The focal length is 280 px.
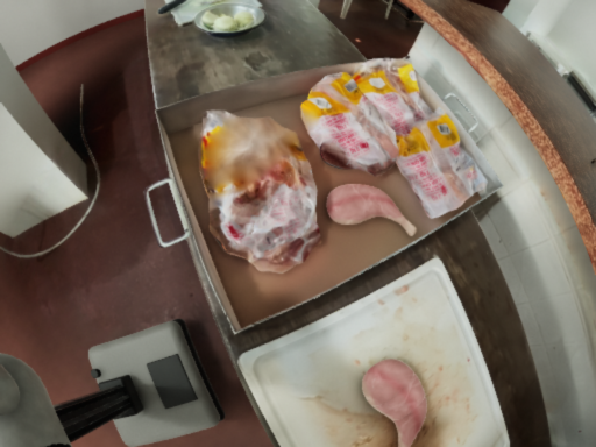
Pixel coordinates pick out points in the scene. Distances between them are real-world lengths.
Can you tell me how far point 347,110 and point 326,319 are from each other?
15.77 inches

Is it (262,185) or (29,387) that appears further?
(262,185)

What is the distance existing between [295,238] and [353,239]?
4.49 inches

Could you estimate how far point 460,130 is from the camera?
0.554m

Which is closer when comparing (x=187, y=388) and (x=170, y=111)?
(x=170, y=111)

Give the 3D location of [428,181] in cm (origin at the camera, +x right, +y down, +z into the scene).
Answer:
(25.7, -8.3, 50.6)

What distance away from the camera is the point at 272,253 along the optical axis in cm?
43.0

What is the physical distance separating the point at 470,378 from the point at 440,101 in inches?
24.02

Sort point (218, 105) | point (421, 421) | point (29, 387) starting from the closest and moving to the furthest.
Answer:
point (29, 387)
point (421, 421)
point (218, 105)

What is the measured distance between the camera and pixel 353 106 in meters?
0.542

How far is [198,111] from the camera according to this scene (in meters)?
0.493

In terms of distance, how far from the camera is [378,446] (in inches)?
13.79

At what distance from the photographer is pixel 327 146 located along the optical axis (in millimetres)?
501

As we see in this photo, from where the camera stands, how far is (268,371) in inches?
14.97

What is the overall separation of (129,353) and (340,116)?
3.698ft

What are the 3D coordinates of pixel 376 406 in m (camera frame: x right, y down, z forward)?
(0.123, 0.287, 0.362)

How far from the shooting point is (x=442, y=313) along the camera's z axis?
45.0 cm
